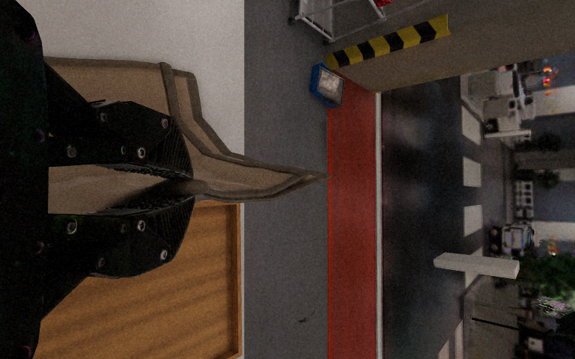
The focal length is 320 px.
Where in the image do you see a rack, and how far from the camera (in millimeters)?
(325, 9), 1820 millimeters

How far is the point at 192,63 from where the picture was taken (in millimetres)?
493

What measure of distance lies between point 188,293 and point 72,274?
40.3 centimetres

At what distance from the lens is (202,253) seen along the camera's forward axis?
49.1 cm

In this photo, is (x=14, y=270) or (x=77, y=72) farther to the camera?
(x=77, y=72)

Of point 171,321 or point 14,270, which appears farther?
point 171,321

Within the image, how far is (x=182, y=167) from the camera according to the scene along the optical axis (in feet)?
0.572

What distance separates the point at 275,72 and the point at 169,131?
1.798 metres

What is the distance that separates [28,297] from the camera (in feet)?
0.218

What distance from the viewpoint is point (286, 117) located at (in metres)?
1.916

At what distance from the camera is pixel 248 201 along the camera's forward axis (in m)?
0.258

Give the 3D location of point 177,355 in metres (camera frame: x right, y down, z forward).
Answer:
(-0.158, 0.254, 0.456)

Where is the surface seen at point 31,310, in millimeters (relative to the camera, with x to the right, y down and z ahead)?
(-54, 28, 67)

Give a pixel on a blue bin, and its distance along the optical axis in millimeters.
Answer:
[312, 90], 2085 millimeters

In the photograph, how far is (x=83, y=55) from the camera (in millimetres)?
378

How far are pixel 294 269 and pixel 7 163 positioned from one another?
1.959 m

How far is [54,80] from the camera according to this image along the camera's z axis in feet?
0.307

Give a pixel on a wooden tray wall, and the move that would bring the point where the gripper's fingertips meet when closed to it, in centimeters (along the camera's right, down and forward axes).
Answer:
(233, 261), offset (-2.4, 13.2, 32.6)

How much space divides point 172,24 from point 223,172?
0.901 feet
